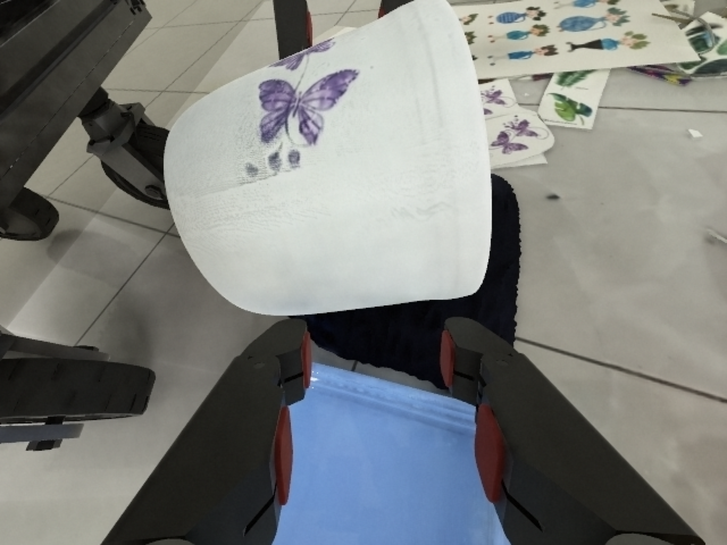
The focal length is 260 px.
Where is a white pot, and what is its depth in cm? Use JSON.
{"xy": [327, 167], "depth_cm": 15.4}
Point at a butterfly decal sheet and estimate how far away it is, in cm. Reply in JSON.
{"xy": [494, 92], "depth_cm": 48.0}
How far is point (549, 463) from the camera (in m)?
0.089
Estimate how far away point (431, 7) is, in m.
0.153
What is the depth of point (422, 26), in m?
0.147
